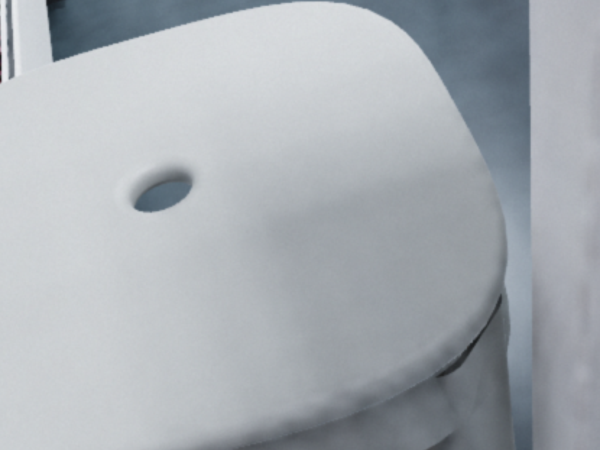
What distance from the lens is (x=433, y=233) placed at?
1.060 feet

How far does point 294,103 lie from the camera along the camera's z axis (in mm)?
398

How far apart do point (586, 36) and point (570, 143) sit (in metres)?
0.037

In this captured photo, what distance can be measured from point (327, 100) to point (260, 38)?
70 millimetres

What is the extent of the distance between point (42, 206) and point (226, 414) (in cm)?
14.8

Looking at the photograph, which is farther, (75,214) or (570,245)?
(75,214)

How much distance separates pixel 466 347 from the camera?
1.005 ft

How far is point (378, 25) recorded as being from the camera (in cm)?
43.1

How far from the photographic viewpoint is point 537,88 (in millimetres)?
247

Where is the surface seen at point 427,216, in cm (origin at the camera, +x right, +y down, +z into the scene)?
(4.7, -0.3, 33.0)

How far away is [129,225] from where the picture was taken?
35.9 cm

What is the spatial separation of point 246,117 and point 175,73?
0.061 meters

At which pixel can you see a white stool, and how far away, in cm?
(139, 421), 28.6 cm

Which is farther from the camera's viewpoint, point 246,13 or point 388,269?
point 246,13

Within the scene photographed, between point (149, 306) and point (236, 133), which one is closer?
point (149, 306)

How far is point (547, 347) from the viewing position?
31.4cm

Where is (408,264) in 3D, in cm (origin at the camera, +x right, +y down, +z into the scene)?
(3.8, 1.4, 31.5)

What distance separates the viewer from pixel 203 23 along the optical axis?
46.5 cm
